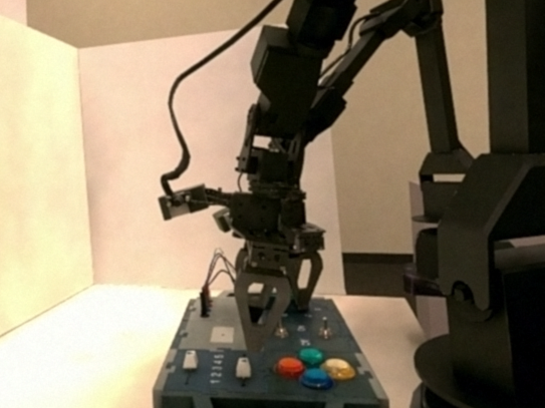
the spot at (x=487, y=311) observed depth = 0.244 m
the spot at (x=497, y=143) distance from the spot at (x=418, y=243) = 0.591 m
true distance the spot at (x=35, y=356) to the spot at (x=299, y=42) = 0.662 m
camera distance the spot at (x=299, y=42) minus the spot at (x=497, y=143) = 0.149 m
camera-to-spot at (x=79, y=306) distance = 1.012 m
